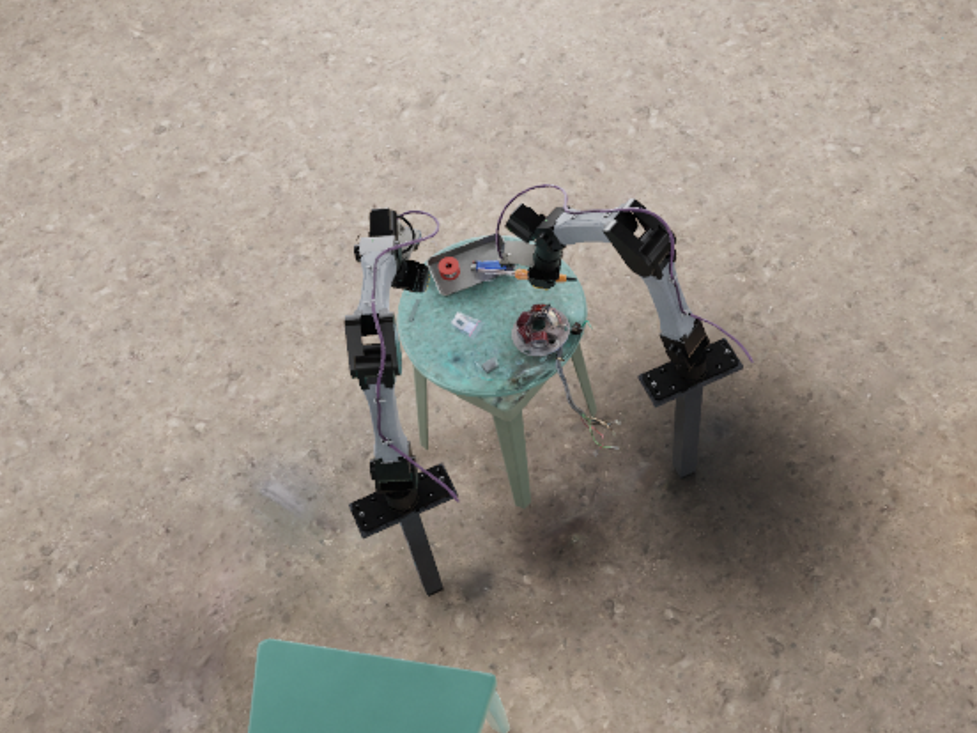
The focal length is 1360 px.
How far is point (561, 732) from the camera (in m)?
2.965
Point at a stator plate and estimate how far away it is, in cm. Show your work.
Position in the image: (558, 333)
Endpoints: (520, 350), (559, 311)
Apparent span = sqrt((559 - 520)^2 + (350 - 311)^2) = 55 px
Physical span: about 11.9 cm
Distance = focal length * physical span / apparent span = 1360 * 11.9 / 55 = 294.3 cm
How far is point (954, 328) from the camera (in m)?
3.456
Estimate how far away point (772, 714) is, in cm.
296.0
